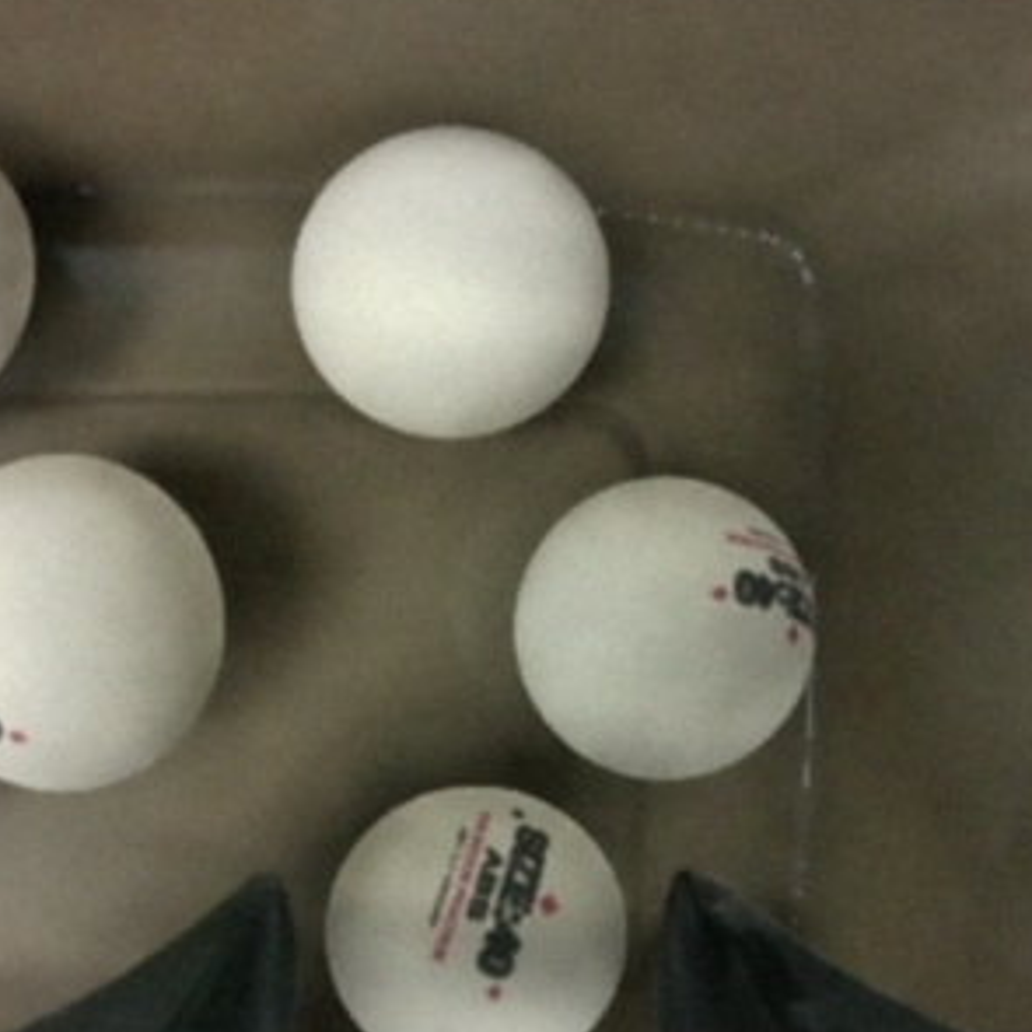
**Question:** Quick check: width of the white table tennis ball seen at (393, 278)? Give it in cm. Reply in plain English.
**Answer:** Width-wise, the white table tennis ball seen at (393, 278) comes in at 3.7 cm.

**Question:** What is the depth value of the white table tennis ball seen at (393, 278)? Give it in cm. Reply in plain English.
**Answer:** Seen from the camera, the white table tennis ball seen at (393, 278) lies at a depth of 9.1 cm.

